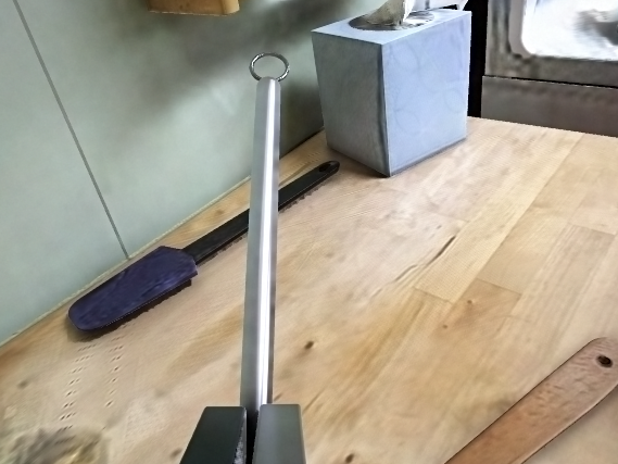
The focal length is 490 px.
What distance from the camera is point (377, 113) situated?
473mm

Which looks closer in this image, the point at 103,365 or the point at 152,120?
the point at 103,365

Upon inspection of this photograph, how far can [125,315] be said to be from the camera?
37.6 centimetres

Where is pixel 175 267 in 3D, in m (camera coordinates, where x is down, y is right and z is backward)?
(0.030, -0.113, -0.413)

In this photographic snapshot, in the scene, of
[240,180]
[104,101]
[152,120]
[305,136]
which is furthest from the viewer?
[305,136]

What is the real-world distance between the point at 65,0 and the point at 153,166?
0.155 metres

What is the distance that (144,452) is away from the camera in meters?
0.294

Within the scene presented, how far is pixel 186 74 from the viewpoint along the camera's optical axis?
45.4cm

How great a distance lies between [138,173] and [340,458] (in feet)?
0.989

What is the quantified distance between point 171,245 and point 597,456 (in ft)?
1.176

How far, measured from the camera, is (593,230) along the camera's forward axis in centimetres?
39.6

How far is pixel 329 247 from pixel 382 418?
16.7cm

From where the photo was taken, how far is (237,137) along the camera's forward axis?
529 mm

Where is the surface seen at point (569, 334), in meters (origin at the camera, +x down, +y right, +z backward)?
(0.063, 0.163, -0.321)

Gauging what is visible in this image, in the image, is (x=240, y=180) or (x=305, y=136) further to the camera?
(x=305, y=136)

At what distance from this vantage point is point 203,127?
0.489 metres

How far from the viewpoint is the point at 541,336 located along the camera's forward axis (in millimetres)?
323
